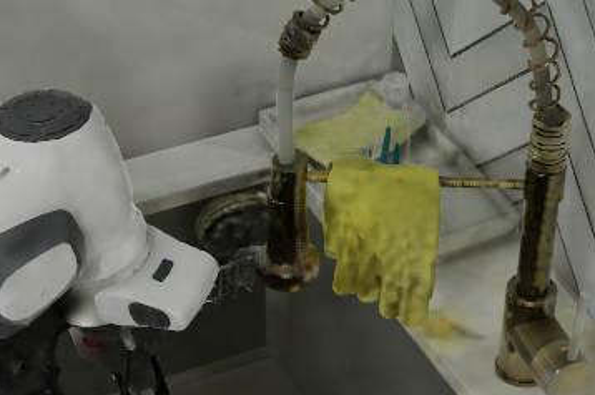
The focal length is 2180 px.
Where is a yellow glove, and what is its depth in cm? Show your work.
Pixel: (368, 211)
Opposite edges: (324, 236), (438, 246)
Apparent span = sqrt((438 - 324)**2 + (246 - 236)**2) = 114 px
Actual span ~ 9.3 cm
Distance = focal length * actual span / apparent span = 2180 * 9.3 / 114 = 177.8 cm
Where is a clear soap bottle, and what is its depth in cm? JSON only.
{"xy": [389, 145], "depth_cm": 199.0}
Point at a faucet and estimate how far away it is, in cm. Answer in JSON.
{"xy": [537, 309], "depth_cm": 179.9}
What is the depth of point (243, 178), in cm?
206.6
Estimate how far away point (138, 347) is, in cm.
164.2
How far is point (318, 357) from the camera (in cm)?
212.9
